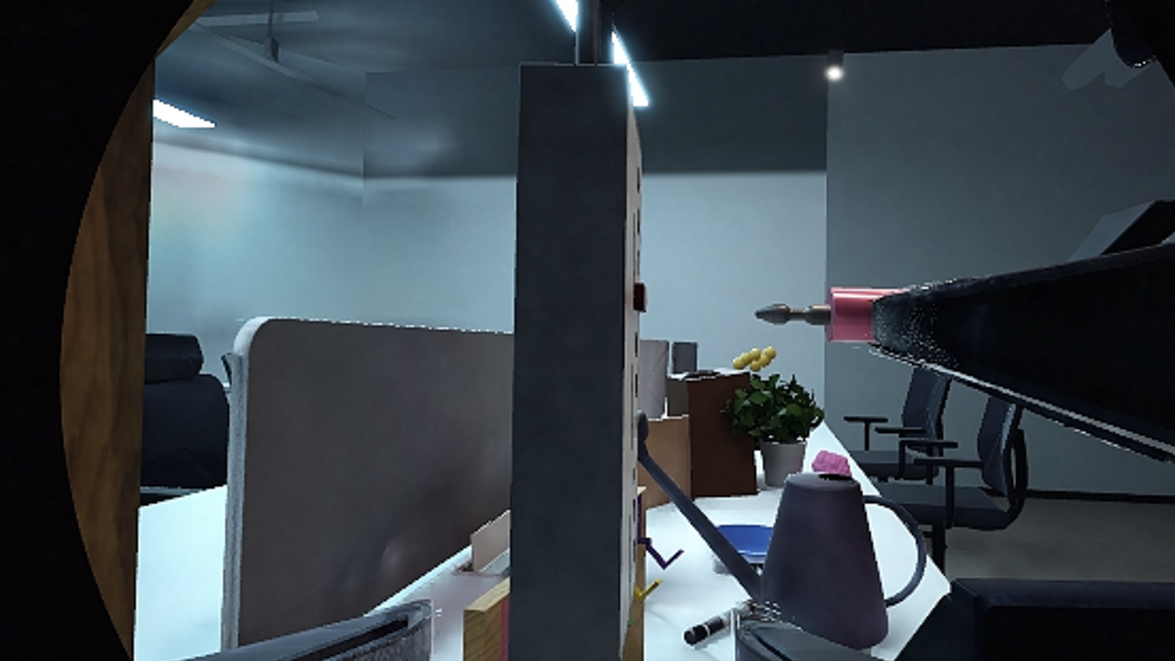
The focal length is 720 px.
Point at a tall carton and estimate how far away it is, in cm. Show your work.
Position in the image: (721, 458)
Endpoints: (706, 370), (716, 496)
Apparent size = √((716 - 706)² + (496 - 370)²) = 126 px
True size ≈ 27.0 cm
Distance from the camera = focal length · true size / apparent size = 720 · 27.0 / 126 = 154.3 cm
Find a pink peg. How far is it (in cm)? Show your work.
Position in the image: (836, 321)
Endpoints: (756, 315), (864, 315)
Apparent size = 864 - 756 = 108 px
True size ≈ 2.3 cm
Distance from the camera = focal length · true size / apparent size = 720 · 2.3 / 108 = 15.3 cm
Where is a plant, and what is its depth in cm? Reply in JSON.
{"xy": [793, 417], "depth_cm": 167.7}
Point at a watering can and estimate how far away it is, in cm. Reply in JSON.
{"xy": [840, 598], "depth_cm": 76.3}
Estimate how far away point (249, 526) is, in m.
0.608
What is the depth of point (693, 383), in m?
1.526
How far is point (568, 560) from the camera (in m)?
0.115
